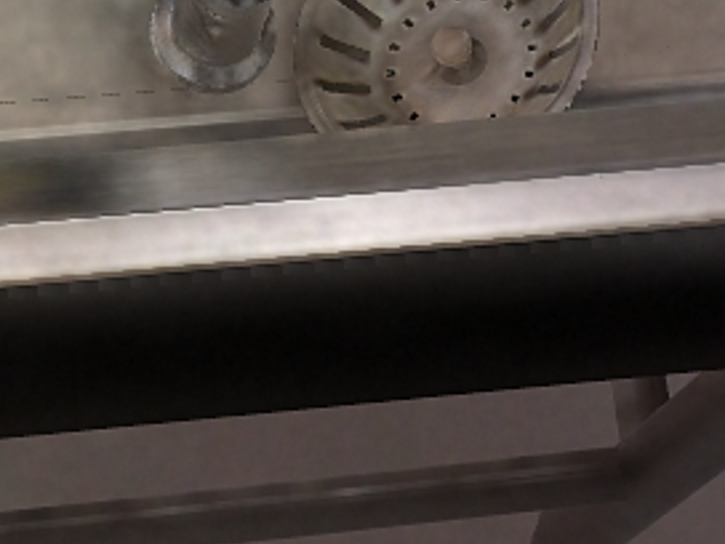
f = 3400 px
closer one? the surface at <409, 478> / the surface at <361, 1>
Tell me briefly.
The surface at <361, 1>, by the look of it.
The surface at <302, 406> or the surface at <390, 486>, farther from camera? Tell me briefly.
The surface at <390, 486>, I'd say.
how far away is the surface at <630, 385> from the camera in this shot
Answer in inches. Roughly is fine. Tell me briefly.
59 inches or so.
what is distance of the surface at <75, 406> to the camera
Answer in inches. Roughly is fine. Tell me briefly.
Roughly 33 inches.
